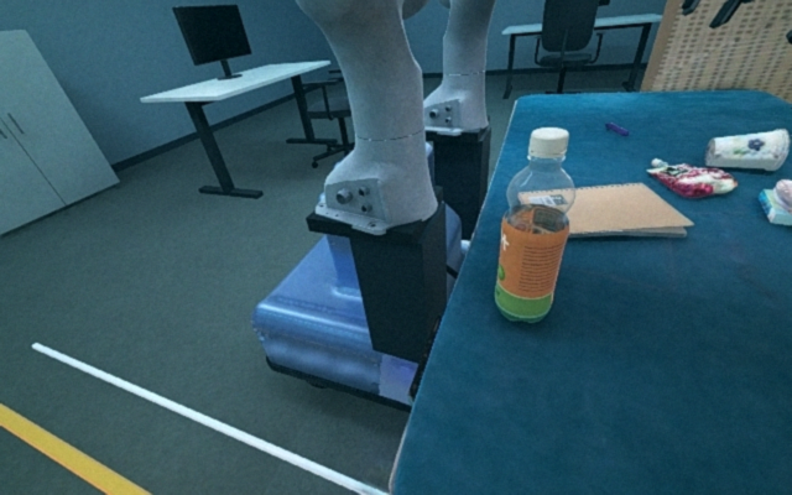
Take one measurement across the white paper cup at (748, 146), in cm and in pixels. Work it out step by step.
True size ≈ 5.9 cm
Edge pixels: (748, 135), (748, 167)
Apparent size = 167 − 135 = 32 px
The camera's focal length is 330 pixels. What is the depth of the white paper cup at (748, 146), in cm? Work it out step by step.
Depth = focal length × true size / apparent size = 330 × 5.9 / 32 = 60.8 cm
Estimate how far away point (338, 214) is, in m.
0.59
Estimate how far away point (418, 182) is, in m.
0.53
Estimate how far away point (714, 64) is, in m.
1.05
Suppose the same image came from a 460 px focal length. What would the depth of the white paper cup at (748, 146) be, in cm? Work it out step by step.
Depth = focal length × true size / apparent size = 460 × 5.9 / 32 = 84.8 cm
